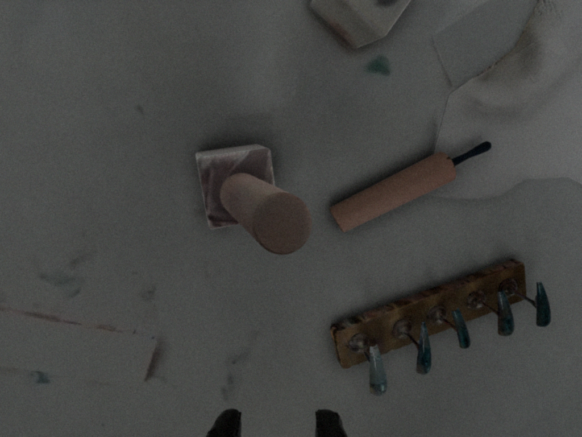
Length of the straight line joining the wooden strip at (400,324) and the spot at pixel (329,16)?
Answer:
approx. 149 mm
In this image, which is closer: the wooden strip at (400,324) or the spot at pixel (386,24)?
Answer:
the spot at pixel (386,24)
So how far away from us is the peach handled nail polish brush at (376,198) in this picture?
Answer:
approx. 181 mm
